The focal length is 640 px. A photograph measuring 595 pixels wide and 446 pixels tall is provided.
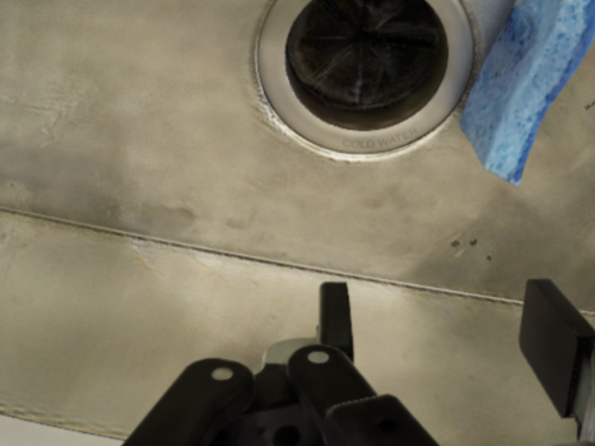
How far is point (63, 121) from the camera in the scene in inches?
13.52

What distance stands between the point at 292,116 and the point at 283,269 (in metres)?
0.096

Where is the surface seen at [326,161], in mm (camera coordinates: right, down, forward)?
(17, -35, 366)

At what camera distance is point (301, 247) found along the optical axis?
0.391m

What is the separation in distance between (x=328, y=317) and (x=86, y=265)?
9.57 inches

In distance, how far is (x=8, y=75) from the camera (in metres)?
0.324

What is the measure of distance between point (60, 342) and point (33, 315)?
0.023m

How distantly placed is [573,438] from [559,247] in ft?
0.430

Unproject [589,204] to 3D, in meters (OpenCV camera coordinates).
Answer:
(0.186, -0.011, 0.379)

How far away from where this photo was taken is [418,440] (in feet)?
0.292

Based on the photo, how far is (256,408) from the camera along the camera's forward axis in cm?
11.5

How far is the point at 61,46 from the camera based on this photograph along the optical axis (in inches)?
12.48

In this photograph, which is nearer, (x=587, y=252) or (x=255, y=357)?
(x=255, y=357)

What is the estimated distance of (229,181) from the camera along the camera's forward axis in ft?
1.207

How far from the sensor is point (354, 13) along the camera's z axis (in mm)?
348

